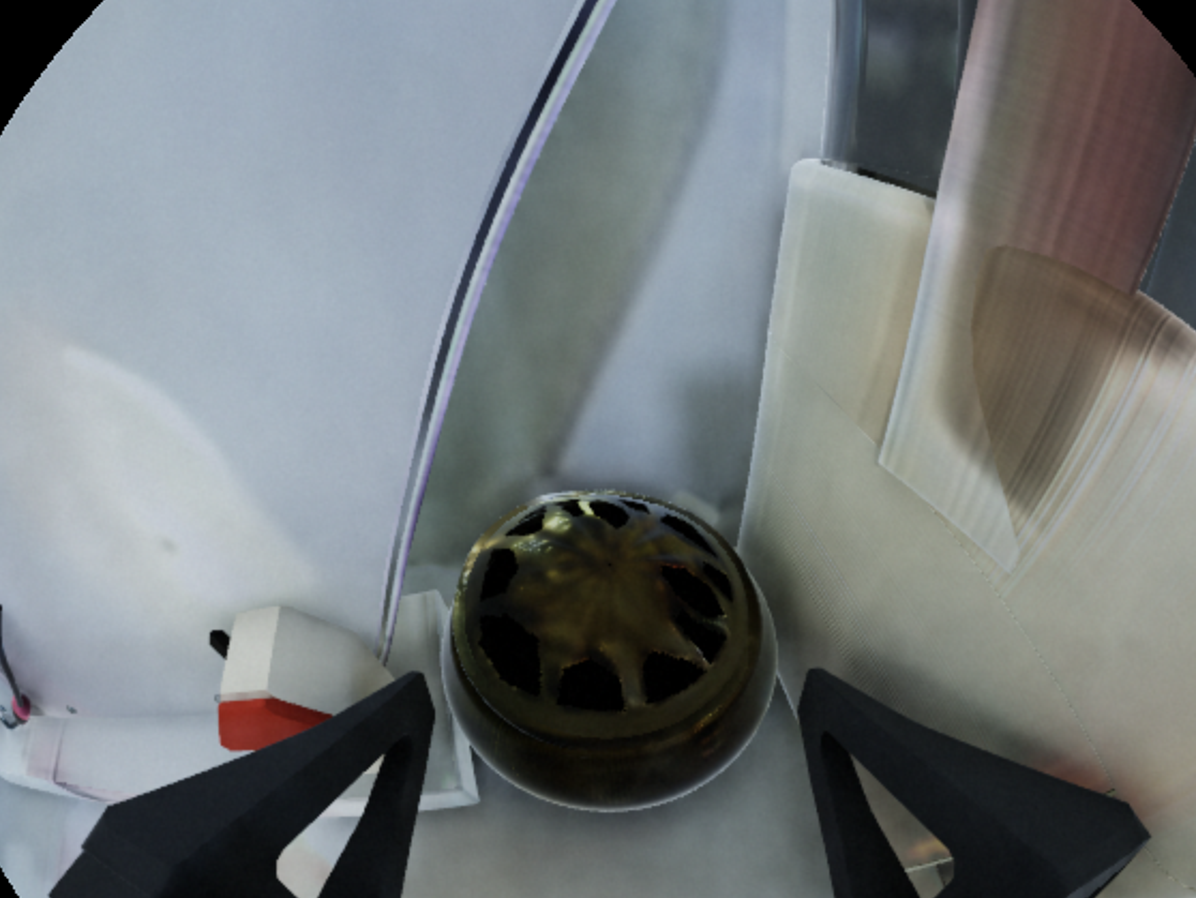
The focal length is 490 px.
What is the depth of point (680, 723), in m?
0.10
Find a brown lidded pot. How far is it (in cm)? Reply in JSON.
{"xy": [721, 746], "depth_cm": 10.7}
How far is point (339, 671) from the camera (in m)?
0.10
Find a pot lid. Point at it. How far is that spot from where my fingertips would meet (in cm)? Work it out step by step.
Where the fingertips would meet: pixel (615, 699), depth ≈ 10.3 cm
Pot lid: pixel (551, 596), depth ≈ 11.1 cm
Ahead = object depth − fingertip depth = 11.1 − 10.3 = 0.8 cm
Right of the fingertips ≈ -1.5 cm
Down from the fingertips ≈ -2.2 cm
Distance = √(ahead² + right² + down²) = √(0.8² + (-1.5)² + (-2.2)²) = 2.8 cm
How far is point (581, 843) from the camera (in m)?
0.12
